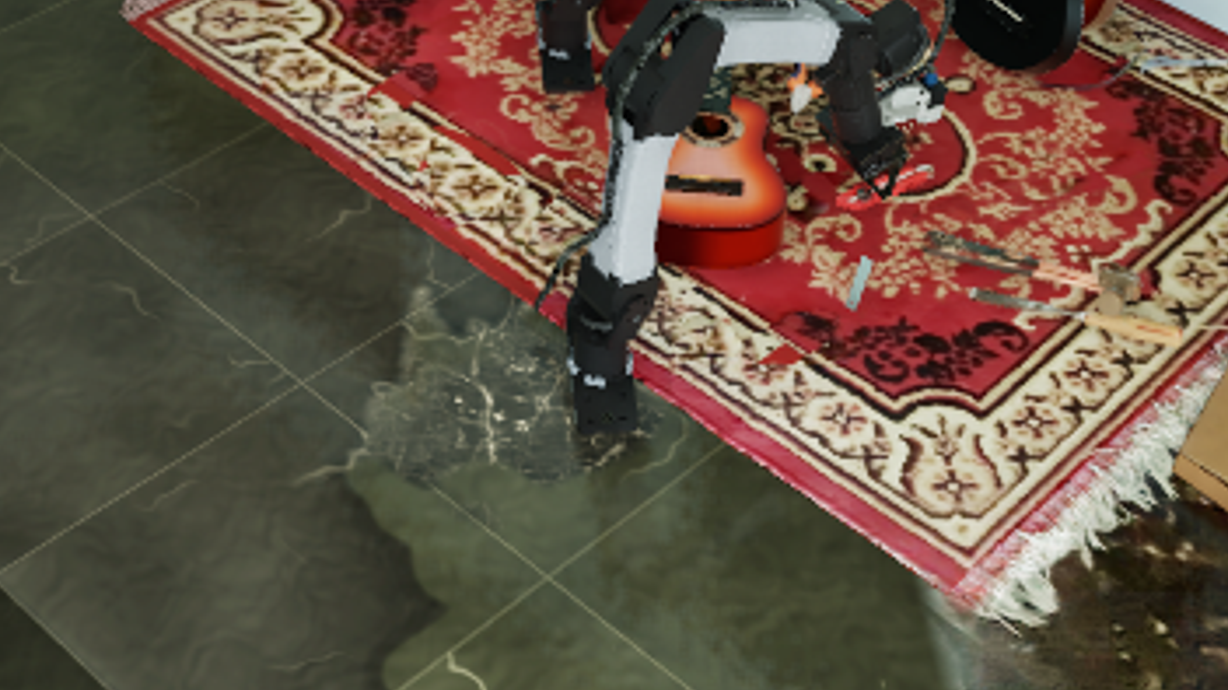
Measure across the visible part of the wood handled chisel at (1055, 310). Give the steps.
Real size: about 25.9 cm
Endpoints: (969, 291), (1181, 338)
Apparent size = sqrt((1181 - 969)^2 + (338 - 291)^2) = 217 px
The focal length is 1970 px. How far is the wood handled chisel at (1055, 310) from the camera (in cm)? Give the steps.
Depth = focal length * real size / apparent size = 1970 * 25.9 / 217 = 235.1 cm
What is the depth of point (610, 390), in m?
2.229
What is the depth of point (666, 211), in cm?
236.8
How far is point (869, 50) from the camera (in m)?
2.148
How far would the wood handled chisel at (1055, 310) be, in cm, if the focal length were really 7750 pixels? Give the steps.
Depth = focal length * real size / apparent size = 7750 * 25.9 / 217 = 925.0 cm
